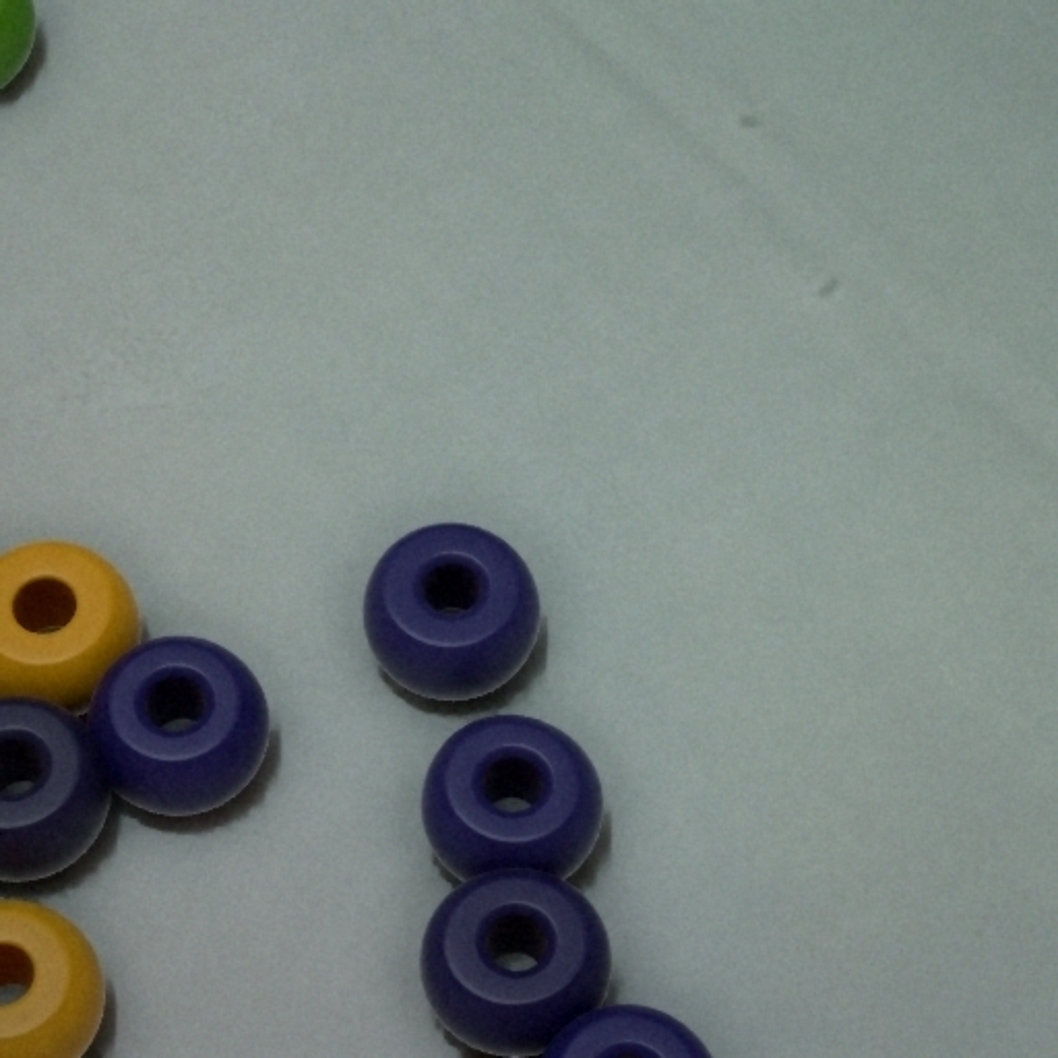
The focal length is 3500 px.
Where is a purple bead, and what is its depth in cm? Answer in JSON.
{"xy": [548, 771], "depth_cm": 57.8}
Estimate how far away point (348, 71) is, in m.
0.670
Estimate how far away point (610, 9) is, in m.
0.678
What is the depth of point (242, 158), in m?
0.659
